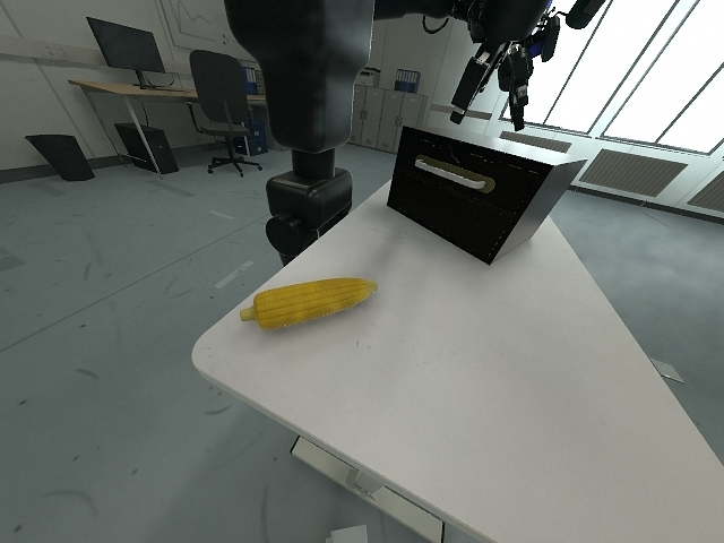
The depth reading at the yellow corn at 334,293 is 11.5 in.
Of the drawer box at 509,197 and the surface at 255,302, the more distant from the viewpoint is the drawer box at 509,197.
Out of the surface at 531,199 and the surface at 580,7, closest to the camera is the surface at 580,7.
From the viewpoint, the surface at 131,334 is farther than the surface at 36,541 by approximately 17.7 in.
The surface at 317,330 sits 11.7 in from the camera.
